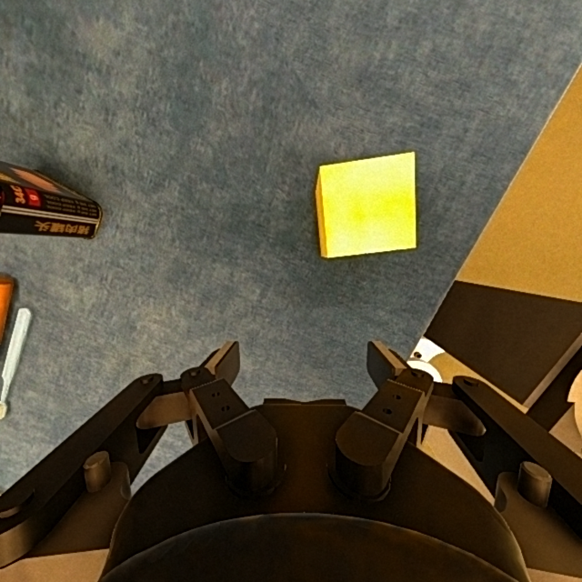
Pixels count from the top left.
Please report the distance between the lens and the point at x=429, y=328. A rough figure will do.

18 inches

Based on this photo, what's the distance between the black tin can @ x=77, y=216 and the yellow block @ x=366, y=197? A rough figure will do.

11 inches

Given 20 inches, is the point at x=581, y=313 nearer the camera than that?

yes

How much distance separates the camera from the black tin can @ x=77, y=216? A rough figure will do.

9 inches

